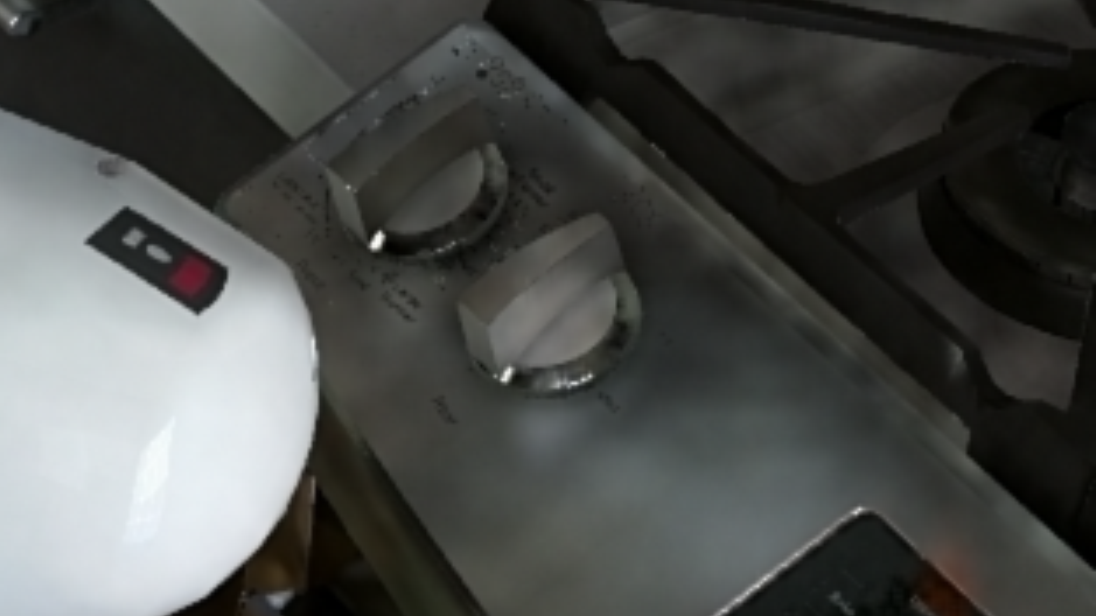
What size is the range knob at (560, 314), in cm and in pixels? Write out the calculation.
True span ~ 5.3 cm
Opposite edges: (473, 358), (630, 280)
Span in the image = sqrt((630 - 473)**2 + (358 - 280)**2) = 175 px
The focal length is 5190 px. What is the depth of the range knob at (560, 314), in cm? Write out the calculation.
Depth = focal length * true span / span in the image = 5190 * 5.3 / 175 = 157.2 cm
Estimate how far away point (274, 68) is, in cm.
169.6
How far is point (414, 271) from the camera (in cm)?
158.0
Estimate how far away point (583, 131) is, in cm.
159.6
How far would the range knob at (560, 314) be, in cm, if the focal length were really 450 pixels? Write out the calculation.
Depth = focal length * true span / span in the image = 450 * 5.3 / 175 = 13.6 cm
